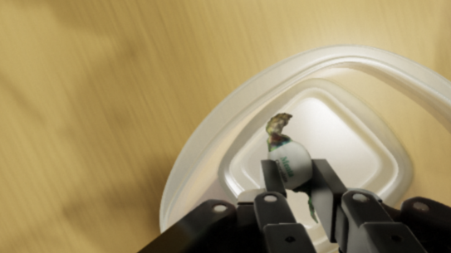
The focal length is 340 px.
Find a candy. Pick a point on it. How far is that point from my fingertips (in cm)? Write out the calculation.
Where the fingertips would meet: at (291, 177), depth ≈ 16.8 cm
Candy: at (291, 174), depth ≈ 16.1 cm
Ahead = object depth - fingertip depth = 16.1 - 16.8 = -0.7 cm
Right of the fingertips ≈ -0.2 cm
Down from the fingertips ≈ -0.3 cm
Total distance = sqrt(ahead^2 + right^2 + down^2) = sqrt((-0.7)^2 + (-0.2)^2 + (-0.3)^2) = 0.8 cm
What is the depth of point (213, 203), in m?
0.120
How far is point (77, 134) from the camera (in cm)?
19.9
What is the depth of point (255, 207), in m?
0.119
